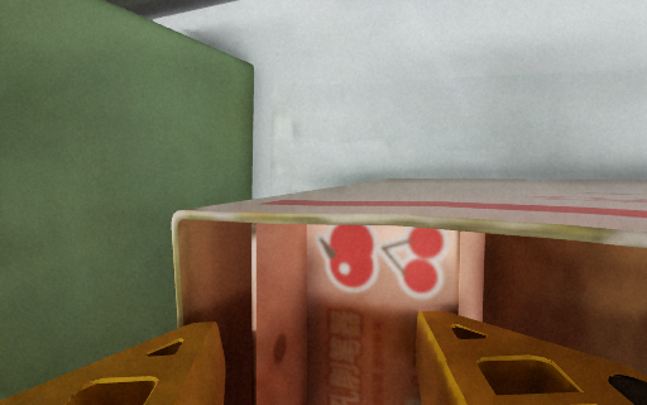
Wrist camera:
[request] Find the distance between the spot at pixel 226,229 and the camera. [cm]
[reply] 10.2 centimetres or so.
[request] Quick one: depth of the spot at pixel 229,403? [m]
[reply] I'd estimate 0.105 metres.
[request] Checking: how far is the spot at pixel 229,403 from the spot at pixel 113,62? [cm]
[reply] They're about 10.0 centimetres apart.
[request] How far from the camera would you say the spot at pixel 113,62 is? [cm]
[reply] 13.9 centimetres.
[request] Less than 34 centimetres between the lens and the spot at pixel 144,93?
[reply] Yes.
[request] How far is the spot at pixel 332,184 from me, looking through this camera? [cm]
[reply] I'd estimate 17.8 centimetres.
